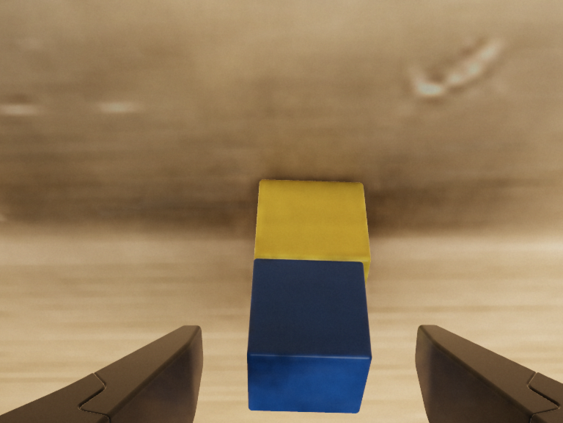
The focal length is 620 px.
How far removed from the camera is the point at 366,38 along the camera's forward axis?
0.438ft

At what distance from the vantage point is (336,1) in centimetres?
12.8

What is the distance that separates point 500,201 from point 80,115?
0.363ft

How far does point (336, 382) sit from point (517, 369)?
4.1 cm

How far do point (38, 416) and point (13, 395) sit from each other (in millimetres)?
183

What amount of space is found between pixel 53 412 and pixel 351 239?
81 millimetres

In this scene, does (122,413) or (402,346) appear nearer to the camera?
(122,413)

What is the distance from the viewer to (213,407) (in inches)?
9.87

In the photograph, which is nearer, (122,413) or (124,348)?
(122,413)

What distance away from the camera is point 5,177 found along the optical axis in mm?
165

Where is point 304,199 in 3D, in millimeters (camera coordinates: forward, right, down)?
(157, 6, -3)

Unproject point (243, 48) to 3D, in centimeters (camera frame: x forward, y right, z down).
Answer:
(13.6, -0.8, -3.6)

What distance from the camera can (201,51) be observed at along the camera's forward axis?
0.137 metres

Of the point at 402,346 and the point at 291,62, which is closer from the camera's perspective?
the point at 291,62

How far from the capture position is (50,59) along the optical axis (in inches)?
5.48

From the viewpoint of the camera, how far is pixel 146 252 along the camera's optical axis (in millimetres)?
185

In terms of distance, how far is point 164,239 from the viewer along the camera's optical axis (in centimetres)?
18.0

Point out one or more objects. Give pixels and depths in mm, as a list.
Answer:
- yellow block [283, 232]: 149 mm
- blue cube [300, 322]: 131 mm
